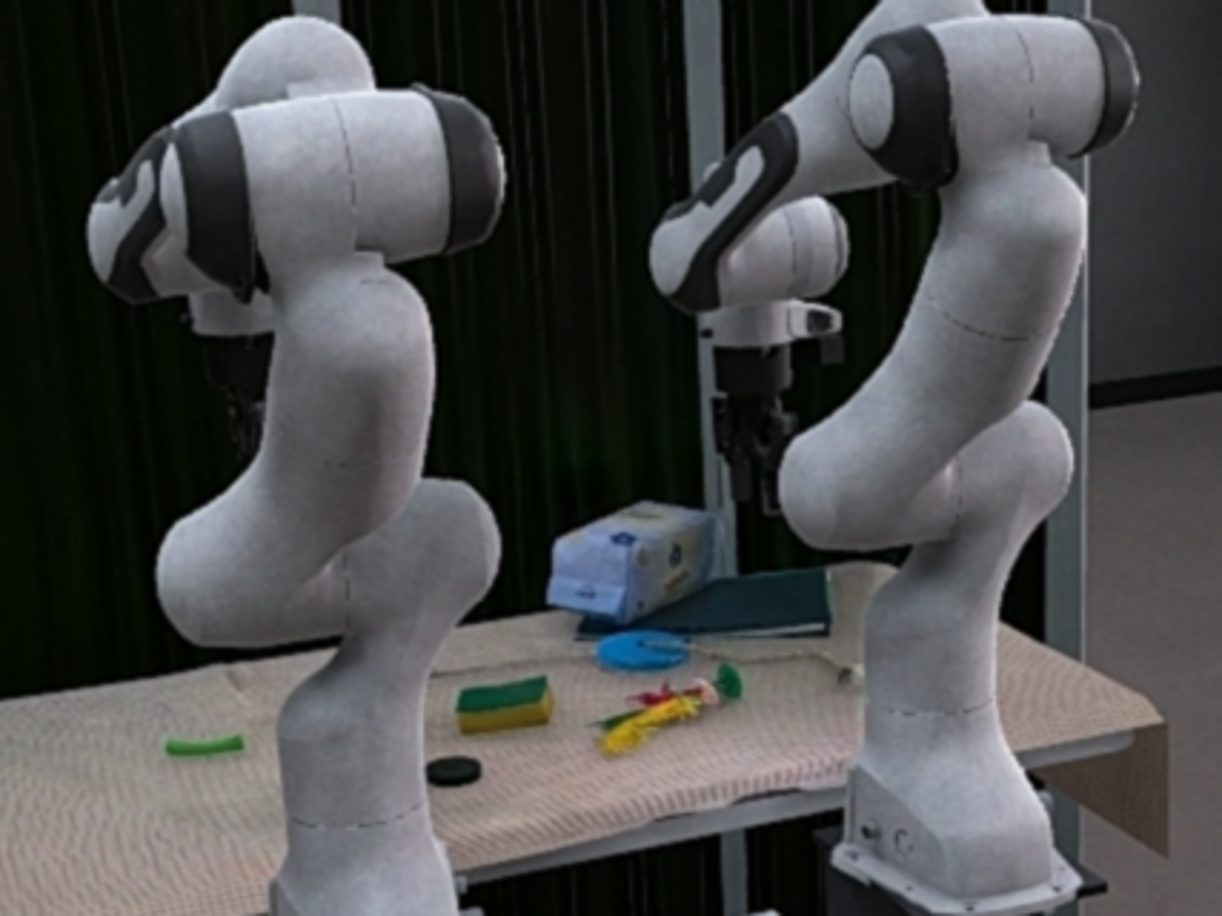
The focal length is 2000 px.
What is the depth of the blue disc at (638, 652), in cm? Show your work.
Physical size ≈ 10.2 cm
Edge pixels: (598, 652), (689, 652)
Size in the image = 689 - 598 = 91 px
Distance from the camera = focal length · physical size / size in the image = 2000 · 10.2 / 91 = 224.2 cm
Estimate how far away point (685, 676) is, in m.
2.204
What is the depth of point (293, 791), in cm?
151.2
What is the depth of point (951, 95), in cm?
141.4
